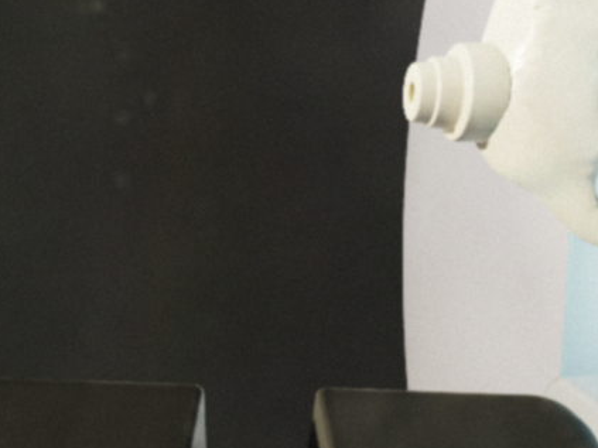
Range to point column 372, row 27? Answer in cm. 101.6 centimetres
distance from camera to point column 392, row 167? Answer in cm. 101.4 centimetres
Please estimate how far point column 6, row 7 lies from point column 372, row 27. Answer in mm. 548 millimetres
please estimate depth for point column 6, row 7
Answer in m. 0.943 metres
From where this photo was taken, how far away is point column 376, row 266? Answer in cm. 100.6 centimetres
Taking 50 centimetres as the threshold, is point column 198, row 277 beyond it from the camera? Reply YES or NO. YES
